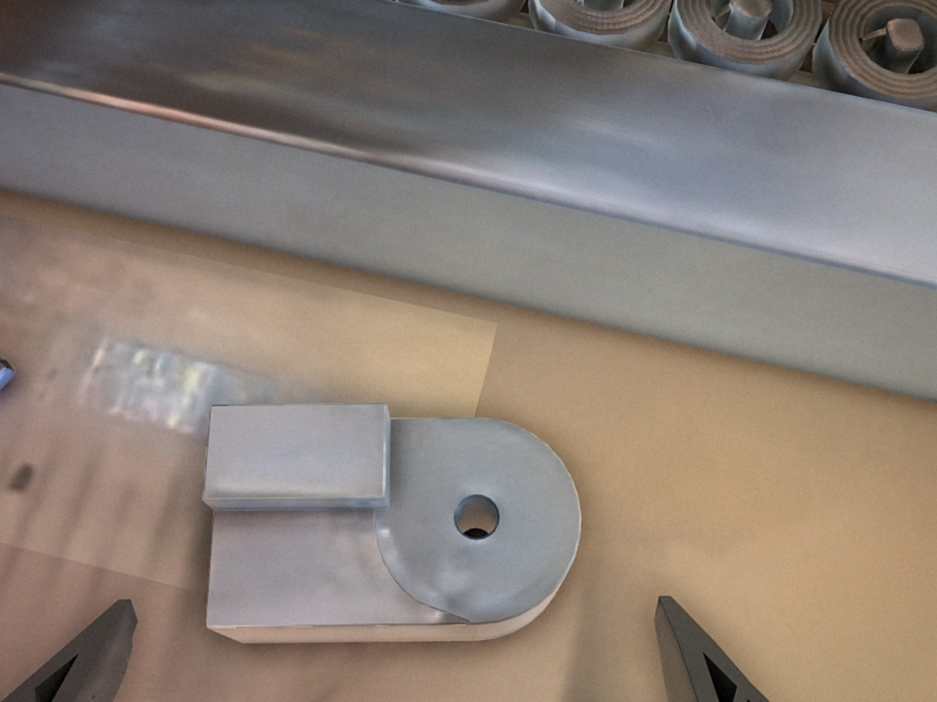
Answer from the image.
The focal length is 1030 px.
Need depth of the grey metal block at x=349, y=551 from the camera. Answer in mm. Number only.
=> 126
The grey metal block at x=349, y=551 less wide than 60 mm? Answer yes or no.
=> yes
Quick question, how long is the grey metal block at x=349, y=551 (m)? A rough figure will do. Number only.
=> 0.05
